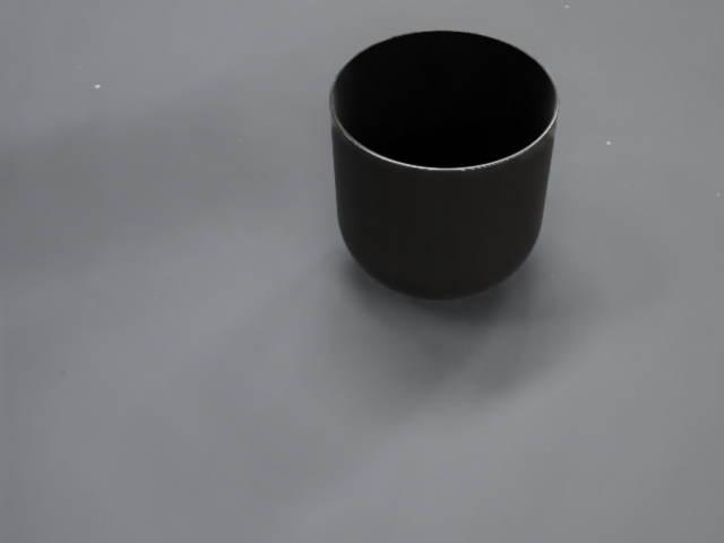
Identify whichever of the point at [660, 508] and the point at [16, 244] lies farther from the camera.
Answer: The point at [16, 244], by depth.
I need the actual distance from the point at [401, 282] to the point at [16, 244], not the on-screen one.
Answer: Best guess: 110mm.
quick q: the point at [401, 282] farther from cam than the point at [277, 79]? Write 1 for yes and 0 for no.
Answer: 0
